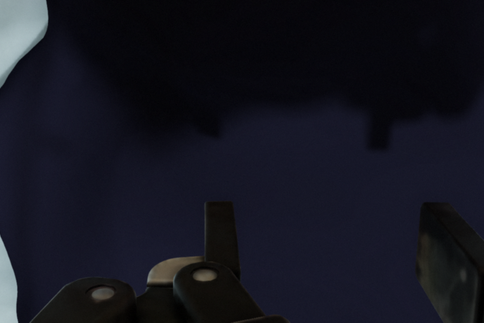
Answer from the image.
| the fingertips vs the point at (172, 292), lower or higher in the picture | higher |
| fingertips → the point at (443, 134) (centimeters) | 7.1 |
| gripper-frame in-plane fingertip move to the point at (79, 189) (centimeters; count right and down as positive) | -8.1, 1.9 |
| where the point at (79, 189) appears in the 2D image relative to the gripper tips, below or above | above |
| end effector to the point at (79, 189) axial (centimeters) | 8.3 |
